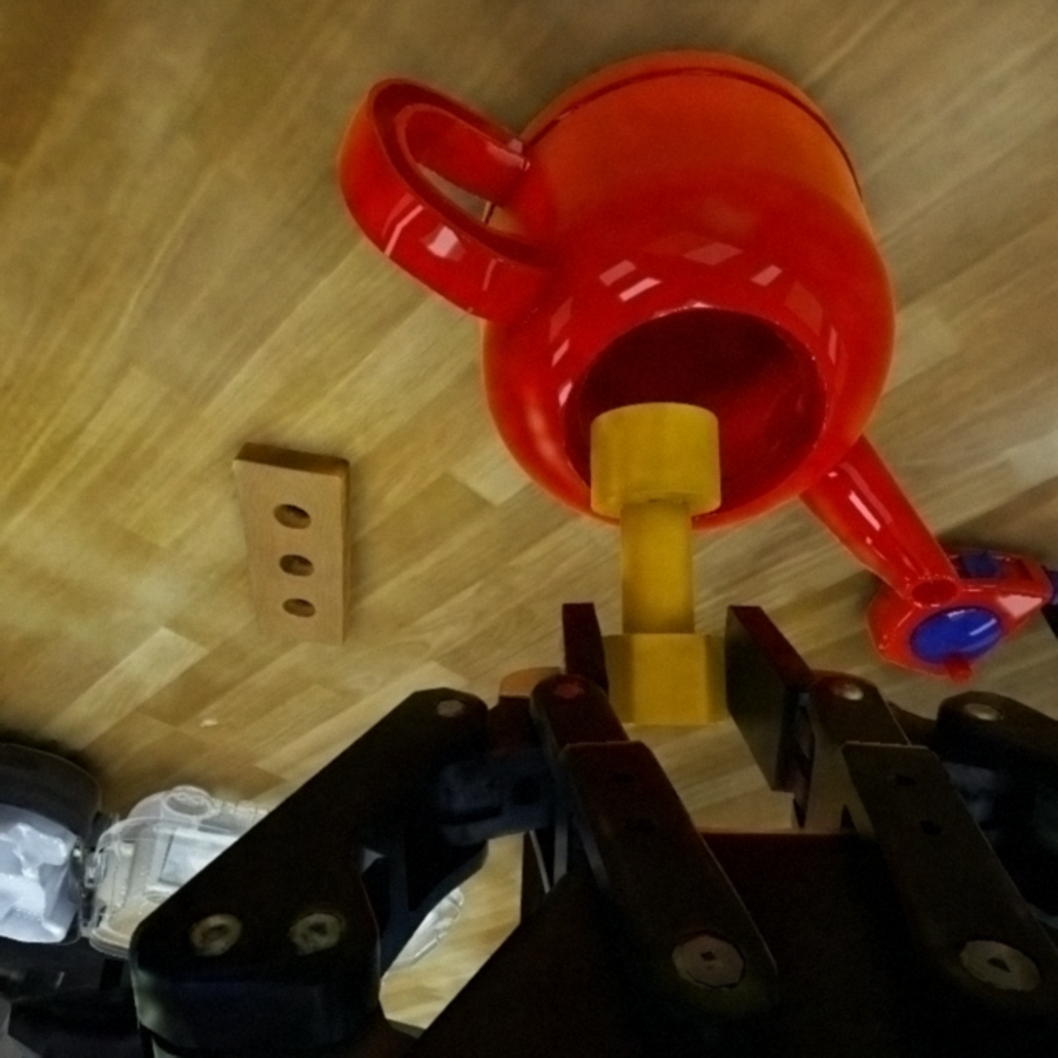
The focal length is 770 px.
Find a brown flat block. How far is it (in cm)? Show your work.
Pixel: (329, 498)
Opposite edges: (246, 544), (349, 544)
Span in pixels = 349 - 246 = 103 px
Actual span: about 4.2 cm
Depth = focal length * actual span / span in pixels = 770 * 4.2 / 103 = 31.4 cm
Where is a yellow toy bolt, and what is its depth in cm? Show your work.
Pixel: (641, 462)
Opposite edges: (653, 402), (662, 724)
Span in pixels = sqrt((662 - 653)^2 + (724 - 402)^2) = 322 px
Actual span: about 6.6 cm
Depth = focal length * actual span / span in pixels = 770 * 6.6 / 322 = 15.8 cm
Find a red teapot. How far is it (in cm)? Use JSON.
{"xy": [730, 239], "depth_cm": 15.0}
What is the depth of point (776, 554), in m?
0.329
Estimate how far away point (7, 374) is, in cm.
27.8
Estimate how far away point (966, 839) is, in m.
0.082
